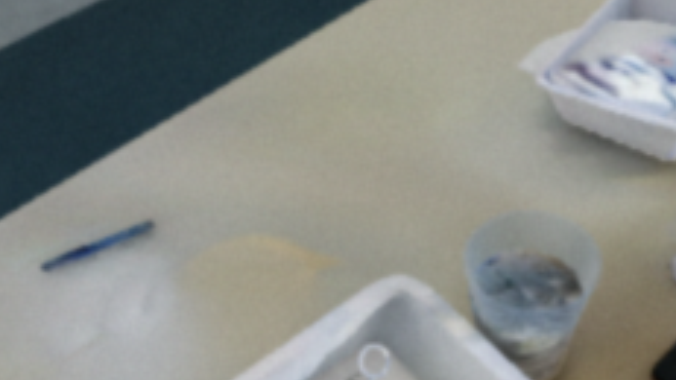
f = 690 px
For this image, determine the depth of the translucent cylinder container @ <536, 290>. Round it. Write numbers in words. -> fifty-three centimetres
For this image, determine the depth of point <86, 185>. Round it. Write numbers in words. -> eighty-five centimetres
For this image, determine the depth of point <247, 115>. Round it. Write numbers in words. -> ninety centimetres
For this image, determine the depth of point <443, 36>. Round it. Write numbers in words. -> ninety-seven centimetres
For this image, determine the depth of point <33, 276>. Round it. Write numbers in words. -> seventy-five centimetres
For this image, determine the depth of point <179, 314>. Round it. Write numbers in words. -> sixty-eight centimetres
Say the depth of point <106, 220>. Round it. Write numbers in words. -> eighty centimetres
